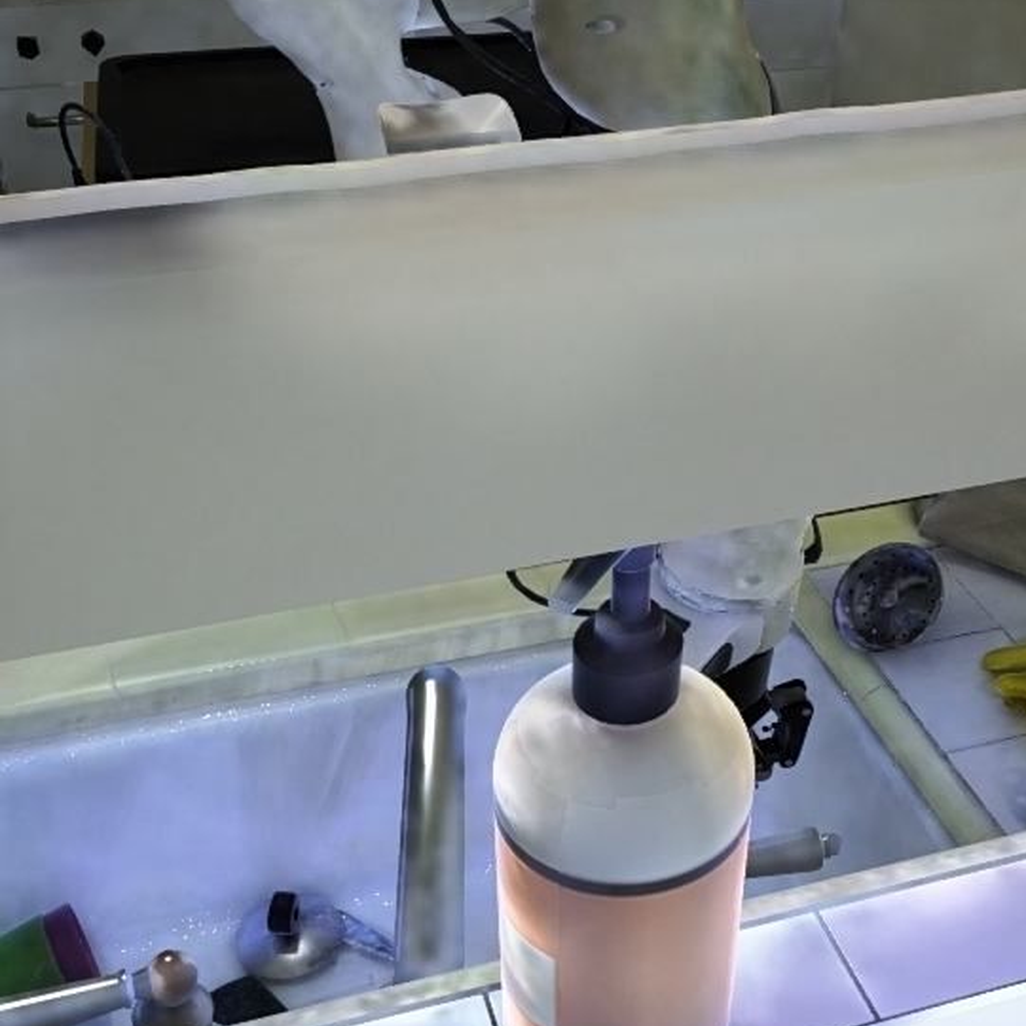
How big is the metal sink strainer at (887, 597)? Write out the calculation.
True size ≈ 8.6 cm
Opposite edges: (834, 624), (940, 571)
Size in the image = √((940 - 834)² + (624 - 571)²) = 119 px
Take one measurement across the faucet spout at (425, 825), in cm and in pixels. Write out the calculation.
True size ≈ 2.8 cm
Opposite edges: (400, 825), (464, 826)
Size in the image = √((464 - 400)² + (826 - 825)²) = 64 px
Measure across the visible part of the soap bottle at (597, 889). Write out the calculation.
True size ≈ 6.3 cm
Opposite edges: (497, 888), (743, 892)
Size in the image = √((743 - 497)² + (892 - 888)²) = 246 px
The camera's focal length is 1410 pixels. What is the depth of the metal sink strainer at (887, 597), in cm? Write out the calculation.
Depth = focal length × true size / size in the image = 1410 × 8.6 / 119 = 101.9 cm
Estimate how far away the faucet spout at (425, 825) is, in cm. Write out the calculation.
Depth = focal length × true size / size in the image = 1410 × 2.8 / 64 = 61.7 cm
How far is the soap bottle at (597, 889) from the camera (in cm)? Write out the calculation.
Depth = focal length × true size / size in the image = 1410 × 6.3 / 246 = 36.1 cm
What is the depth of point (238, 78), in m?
1.481
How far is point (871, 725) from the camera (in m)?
0.976
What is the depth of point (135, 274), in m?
0.197
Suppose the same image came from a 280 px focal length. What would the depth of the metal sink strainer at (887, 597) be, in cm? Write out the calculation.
Depth = focal length × true size / size in the image = 280 × 8.6 / 119 = 20.2 cm
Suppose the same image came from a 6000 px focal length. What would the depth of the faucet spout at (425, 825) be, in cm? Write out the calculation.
Depth = focal length × true size / size in the image = 6000 × 2.8 / 64 = 262.5 cm
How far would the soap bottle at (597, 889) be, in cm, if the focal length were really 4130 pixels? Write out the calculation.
Depth = focal length × true size / size in the image = 4130 × 6.3 / 246 = 105.8 cm
